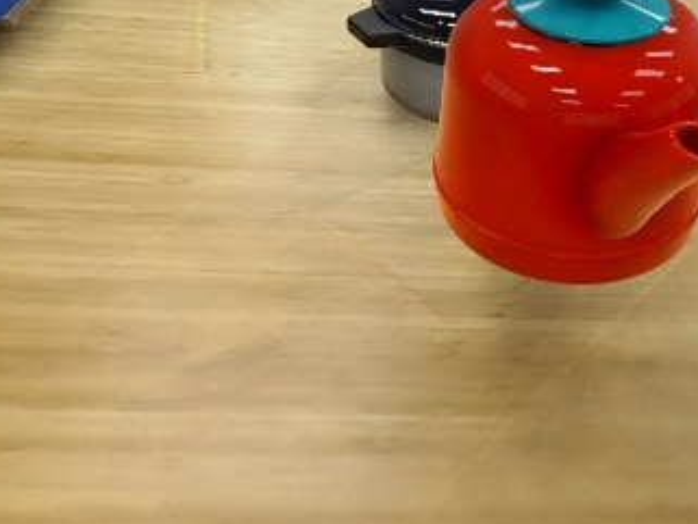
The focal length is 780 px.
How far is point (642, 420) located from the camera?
0.299 metres

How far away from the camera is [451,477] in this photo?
0.291 m

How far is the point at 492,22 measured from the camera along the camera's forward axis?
0.821 ft

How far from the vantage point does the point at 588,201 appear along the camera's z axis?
0.239 metres

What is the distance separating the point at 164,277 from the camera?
0.378 metres

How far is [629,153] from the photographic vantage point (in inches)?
8.18

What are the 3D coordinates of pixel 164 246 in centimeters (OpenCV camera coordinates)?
(-8.1, -0.9, 39.3)

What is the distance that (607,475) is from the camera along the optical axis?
284 mm

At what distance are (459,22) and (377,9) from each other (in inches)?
7.32

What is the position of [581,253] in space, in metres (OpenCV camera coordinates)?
(0.080, -0.003, 0.257)

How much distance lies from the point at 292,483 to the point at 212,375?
0.062 meters

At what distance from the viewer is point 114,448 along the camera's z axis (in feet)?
1.033

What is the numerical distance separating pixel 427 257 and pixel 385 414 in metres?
0.090

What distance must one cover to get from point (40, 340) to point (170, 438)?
78 millimetres

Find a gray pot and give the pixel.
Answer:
(409, 79)

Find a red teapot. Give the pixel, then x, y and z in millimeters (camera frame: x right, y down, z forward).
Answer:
(625, 148), at (80, -33, 212)
